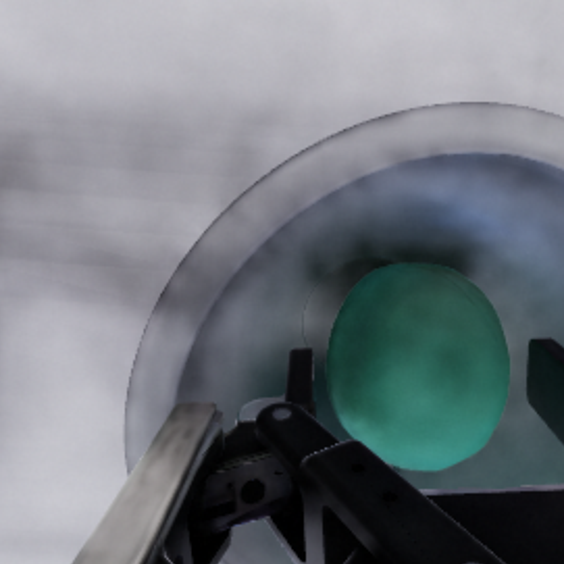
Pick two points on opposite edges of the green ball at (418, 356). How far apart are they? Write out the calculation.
Real size ≈ 6.4 cm
Edge pixels: (418, 262), (418, 472)
Apparent size = 472 - 262 = 210 px
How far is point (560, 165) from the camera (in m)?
0.123
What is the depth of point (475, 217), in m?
0.174
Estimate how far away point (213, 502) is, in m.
0.107
